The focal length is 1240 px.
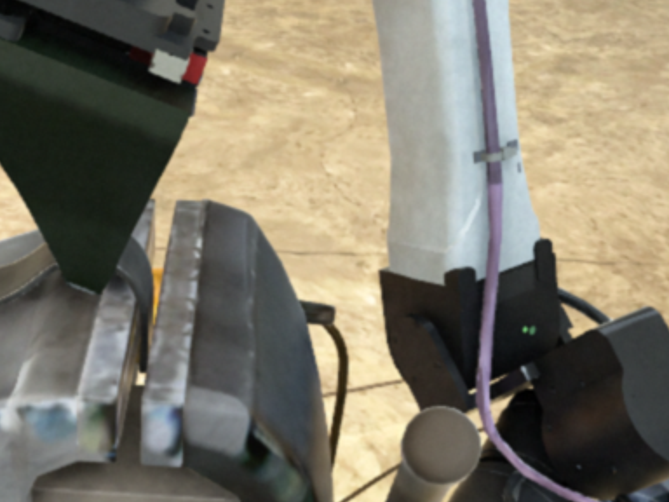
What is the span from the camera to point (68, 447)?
0.359m

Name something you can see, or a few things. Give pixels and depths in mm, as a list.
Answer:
- grinder black power cord (333, 434): 744 mm

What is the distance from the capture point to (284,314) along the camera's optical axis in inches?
17.11

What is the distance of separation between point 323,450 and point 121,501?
0.071m

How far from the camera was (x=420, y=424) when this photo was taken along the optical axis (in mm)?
271

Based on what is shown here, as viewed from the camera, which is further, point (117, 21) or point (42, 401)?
point (42, 401)

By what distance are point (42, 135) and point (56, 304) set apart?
0.237ft

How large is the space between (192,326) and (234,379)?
0.025m

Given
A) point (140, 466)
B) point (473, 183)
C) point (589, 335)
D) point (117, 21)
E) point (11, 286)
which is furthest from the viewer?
point (473, 183)

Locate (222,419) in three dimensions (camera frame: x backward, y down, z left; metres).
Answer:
(-0.357, 0.049, 0.032)

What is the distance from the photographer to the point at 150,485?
1.352 feet

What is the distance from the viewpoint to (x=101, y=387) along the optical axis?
35.3 cm

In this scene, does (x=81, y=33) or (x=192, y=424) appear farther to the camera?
(x=192, y=424)

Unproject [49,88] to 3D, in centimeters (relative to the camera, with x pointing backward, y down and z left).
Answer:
(-32.7, -4.4, 7.6)

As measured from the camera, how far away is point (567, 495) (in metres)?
0.542

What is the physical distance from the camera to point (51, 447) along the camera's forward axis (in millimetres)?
359

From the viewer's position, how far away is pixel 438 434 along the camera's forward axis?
269 millimetres

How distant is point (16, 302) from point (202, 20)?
122 millimetres
